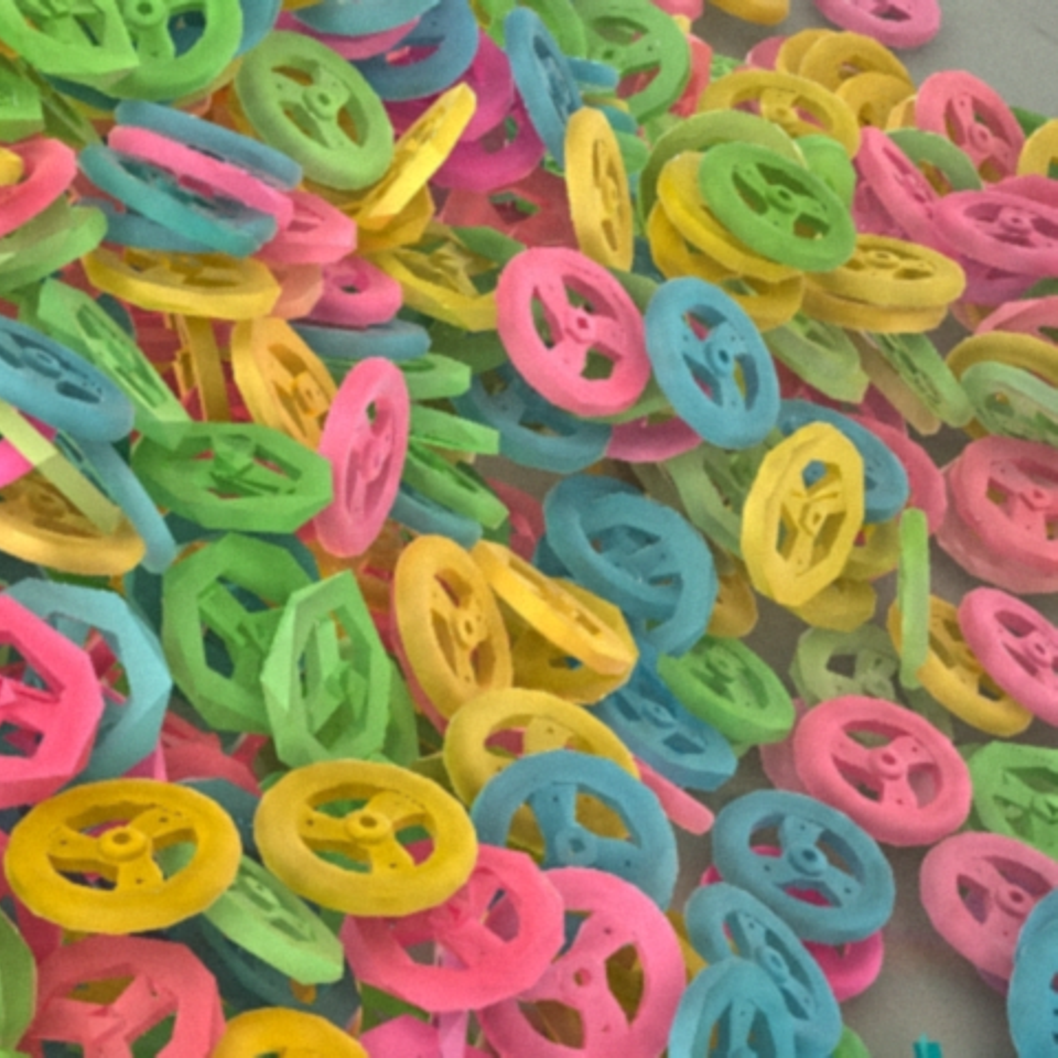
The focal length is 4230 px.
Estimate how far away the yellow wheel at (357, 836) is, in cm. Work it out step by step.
Real size ≈ 3.0 cm
Opposite edges: (253, 830), (475, 844)
Size in the image = √((475 - 253)² + (844 - 830)²) = 222 px
Depth = focal length · real size / size in the image = 4230 · 3.0 / 222 = 57.2 cm
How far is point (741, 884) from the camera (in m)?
0.650
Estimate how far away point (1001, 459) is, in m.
0.754
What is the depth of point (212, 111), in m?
0.681
